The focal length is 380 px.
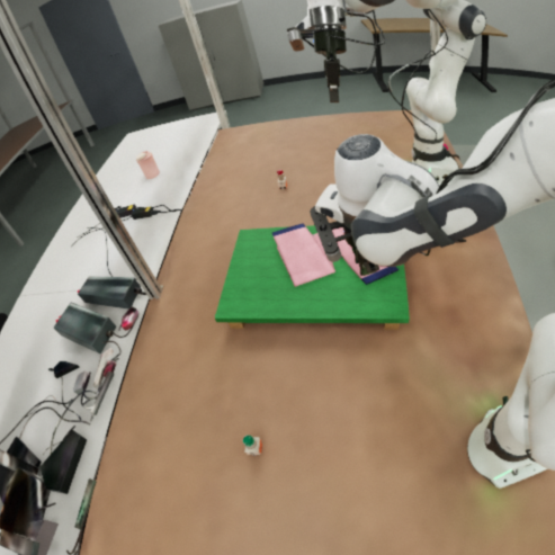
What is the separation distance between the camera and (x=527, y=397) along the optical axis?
0.523m

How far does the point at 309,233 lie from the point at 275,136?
2.935 ft

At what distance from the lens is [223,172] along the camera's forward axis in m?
1.679

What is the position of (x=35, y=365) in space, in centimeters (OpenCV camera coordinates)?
(-86.2, 29.7, 112.9)

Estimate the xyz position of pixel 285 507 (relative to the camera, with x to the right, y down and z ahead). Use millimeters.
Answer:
(23, 498, 719)

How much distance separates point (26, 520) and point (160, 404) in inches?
20.26

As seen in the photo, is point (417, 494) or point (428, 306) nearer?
point (417, 494)

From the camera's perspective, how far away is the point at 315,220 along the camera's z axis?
0.735 meters

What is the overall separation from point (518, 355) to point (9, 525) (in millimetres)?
1409

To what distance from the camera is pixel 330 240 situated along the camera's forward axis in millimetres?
702

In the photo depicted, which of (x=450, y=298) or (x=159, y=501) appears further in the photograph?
(x=450, y=298)

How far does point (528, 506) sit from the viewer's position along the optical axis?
0.596 metres

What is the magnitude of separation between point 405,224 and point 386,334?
0.557m

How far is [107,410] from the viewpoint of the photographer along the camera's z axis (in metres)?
0.962

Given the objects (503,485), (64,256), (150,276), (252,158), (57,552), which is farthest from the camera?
(252,158)

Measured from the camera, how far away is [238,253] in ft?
3.834

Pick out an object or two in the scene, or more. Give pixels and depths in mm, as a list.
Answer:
- power supply (122, 286): 1213 mm
- black angular block (68, 453): 845 mm
- board (249, 274): 1100 mm
- jogging trousers (301, 248): 1113 mm

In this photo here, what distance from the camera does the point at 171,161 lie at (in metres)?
1.889
